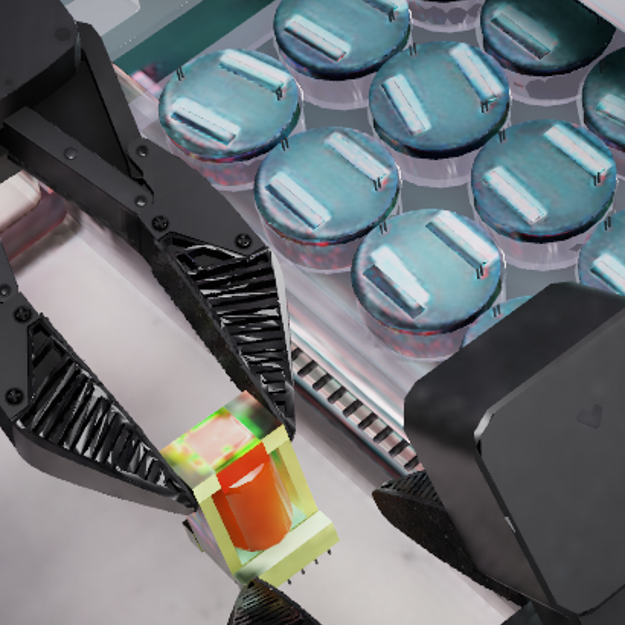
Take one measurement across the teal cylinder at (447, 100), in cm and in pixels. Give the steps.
Real span ≈ 6.1 cm
Opposite edges: (368, 100), (508, 100)
Apparent span = 508 − 368 = 140 px
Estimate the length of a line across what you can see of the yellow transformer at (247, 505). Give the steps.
Real span ≈ 5.4 cm
Opposite edges: (205, 419), (285, 580)
Apparent span = √((285 − 205)² + (580 − 419)²) = 180 px
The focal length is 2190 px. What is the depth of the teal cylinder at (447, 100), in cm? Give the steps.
Depth = focal length × real span ÷ apparent span = 2190 × 6.1 ÷ 140 = 95.4 cm
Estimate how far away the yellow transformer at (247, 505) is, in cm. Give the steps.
Depth = focal length × real span ÷ apparent span = 2190 × 5.4 ÷ 180 = 65.7 cm
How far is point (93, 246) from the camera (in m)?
1.092
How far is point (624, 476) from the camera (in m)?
0.399
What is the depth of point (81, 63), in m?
0.662
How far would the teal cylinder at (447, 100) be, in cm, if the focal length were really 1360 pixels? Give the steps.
Depth = focal length × real span ÷ apparent span = 1360 × 6.1 ÷ 140 = 59.3 cm
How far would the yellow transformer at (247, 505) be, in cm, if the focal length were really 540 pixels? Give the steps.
Depth = focal length × real span ÷ apparent span = 540 × 5.4 ÷ 180 = 16.2 cm
